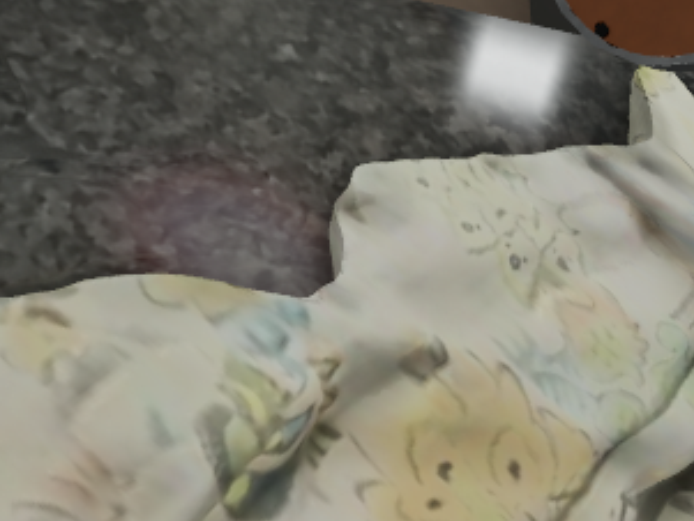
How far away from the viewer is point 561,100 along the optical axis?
617mm

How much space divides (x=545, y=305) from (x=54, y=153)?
240 mm

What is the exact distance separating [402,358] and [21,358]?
0.475 ft

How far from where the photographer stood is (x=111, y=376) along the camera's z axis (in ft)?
1.29

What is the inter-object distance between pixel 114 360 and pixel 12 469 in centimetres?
6.2

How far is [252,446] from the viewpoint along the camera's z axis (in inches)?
14.16

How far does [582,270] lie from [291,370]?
0.15m

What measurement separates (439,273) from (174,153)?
0.15 metres

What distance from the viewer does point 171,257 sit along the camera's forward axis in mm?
464

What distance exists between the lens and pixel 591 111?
2.013 feet

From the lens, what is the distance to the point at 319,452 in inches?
15.13

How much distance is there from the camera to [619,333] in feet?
1.36

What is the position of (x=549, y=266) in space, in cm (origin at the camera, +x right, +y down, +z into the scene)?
(9.3, 0.3, 46.7)

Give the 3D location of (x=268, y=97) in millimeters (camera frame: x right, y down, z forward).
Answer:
(-41, -86, 565)

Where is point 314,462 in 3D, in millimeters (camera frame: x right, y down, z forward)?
(-12, 75, 381)

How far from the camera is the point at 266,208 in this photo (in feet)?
1.64

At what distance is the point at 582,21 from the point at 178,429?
0.19m

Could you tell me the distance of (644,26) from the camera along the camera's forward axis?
0.25 metres
